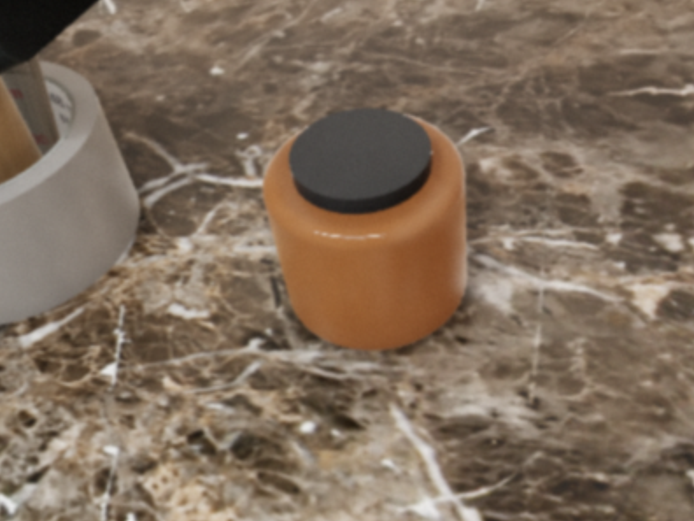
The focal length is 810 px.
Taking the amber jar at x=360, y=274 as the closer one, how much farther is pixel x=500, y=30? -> Roughly 15.9 cm
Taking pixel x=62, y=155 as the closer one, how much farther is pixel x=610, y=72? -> Roughly 8.2 cm
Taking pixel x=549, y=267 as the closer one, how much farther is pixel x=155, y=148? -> Roughly 7.6 cm
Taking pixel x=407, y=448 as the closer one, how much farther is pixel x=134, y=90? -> Roughly 15.2 cm
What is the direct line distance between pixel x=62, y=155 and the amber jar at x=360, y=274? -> Roughly 11.6 cm
